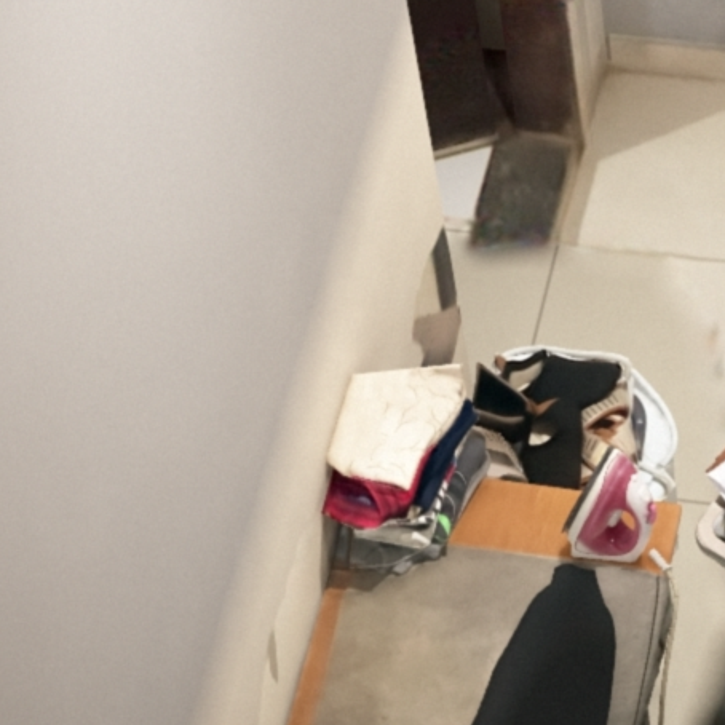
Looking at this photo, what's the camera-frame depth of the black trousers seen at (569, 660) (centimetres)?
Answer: About 448 cm.
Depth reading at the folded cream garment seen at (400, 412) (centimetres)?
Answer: About 454 cm.
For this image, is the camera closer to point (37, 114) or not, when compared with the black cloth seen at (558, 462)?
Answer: Yep.
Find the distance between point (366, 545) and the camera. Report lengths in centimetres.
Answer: About 456 cm.
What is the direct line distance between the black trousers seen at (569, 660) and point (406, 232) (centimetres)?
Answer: About 72 cm.
